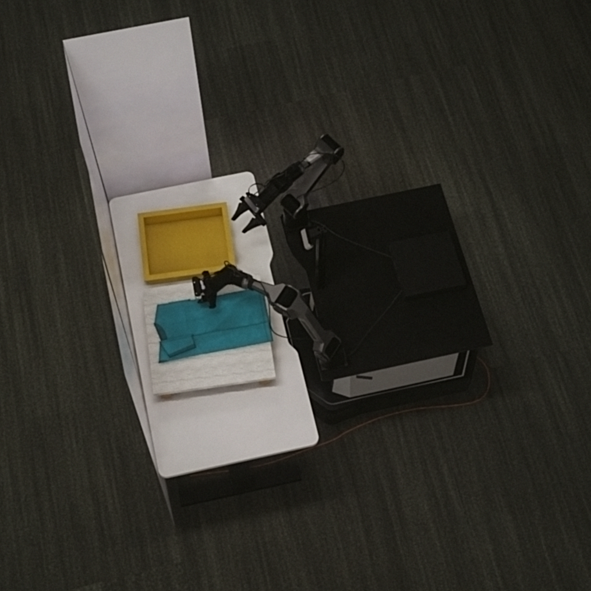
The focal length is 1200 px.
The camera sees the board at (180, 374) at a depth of four hundred forty-one centimetres.
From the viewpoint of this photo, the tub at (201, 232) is four hundred seventy-eight centimetres away.
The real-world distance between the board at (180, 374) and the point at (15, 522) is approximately one hundred nineteen centimetres.
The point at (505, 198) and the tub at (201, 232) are one hundred sixty-seven centimetres apart.
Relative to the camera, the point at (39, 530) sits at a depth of five hundred three centimetres.
